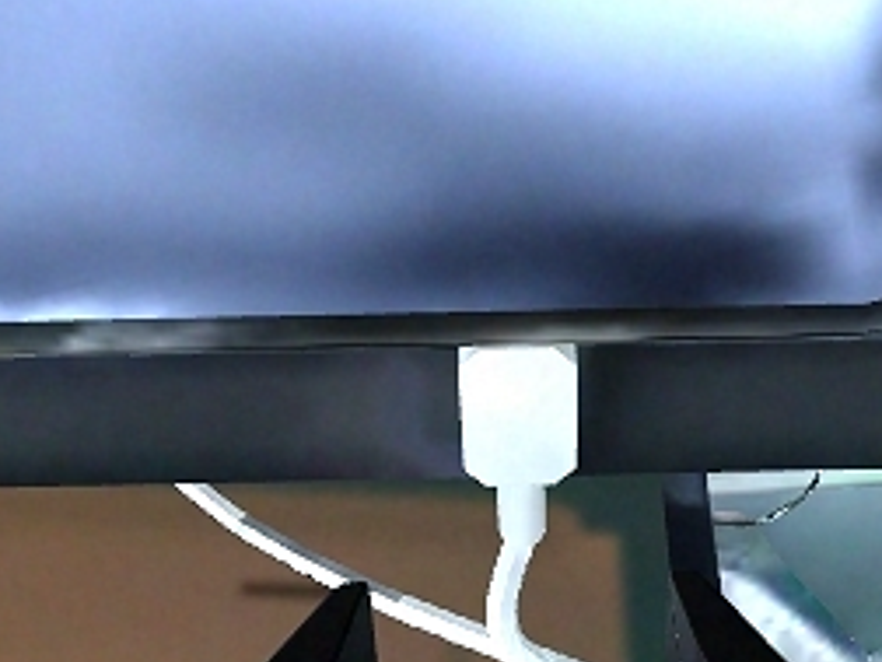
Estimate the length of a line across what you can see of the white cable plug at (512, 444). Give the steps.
Actual span: about 1.3 cm
Edges: (462, 444), (577, 444)
Apparent span = 577 - 462 = 115 px
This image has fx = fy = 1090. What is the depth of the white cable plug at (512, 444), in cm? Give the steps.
Distance from the camera = focal length * actual span / apparent span = 1090 * 1.3 / 115 = 12.3 cm
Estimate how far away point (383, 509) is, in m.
0.417
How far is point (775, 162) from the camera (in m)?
0.101
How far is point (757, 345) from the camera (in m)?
0.120
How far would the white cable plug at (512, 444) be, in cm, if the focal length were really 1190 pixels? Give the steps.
Distance from the camera = focal length * actual span / apparent span = 1190 * 1.3 / 115 = 13.5 cm
